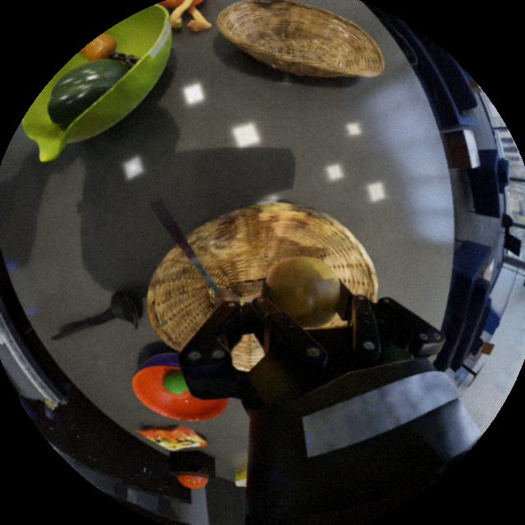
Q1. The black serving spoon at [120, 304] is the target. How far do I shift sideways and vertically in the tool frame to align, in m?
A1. left: 0.219, down: 0.040

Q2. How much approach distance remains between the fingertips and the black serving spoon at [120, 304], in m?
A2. 0.016

